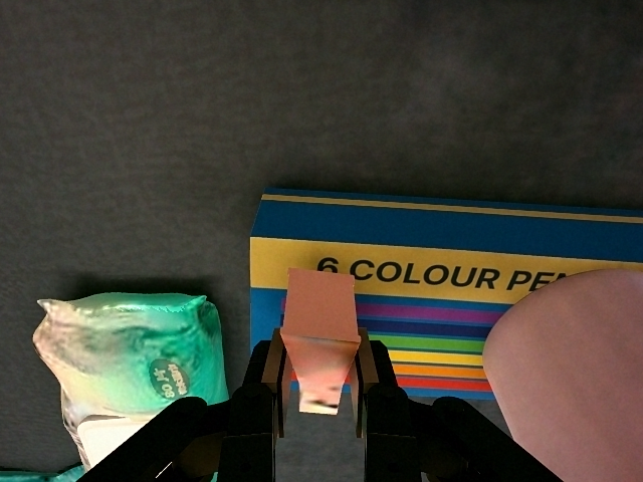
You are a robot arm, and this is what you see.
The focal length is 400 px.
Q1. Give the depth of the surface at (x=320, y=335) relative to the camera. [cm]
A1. 12.8 cm

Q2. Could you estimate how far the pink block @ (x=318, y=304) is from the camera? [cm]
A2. 14.0 cm

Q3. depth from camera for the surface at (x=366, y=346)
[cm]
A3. 14.5 cm

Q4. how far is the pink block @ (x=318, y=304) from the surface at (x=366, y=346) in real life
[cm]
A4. 2.4 cm

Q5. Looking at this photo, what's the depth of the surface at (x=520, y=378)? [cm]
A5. 16.3 cm

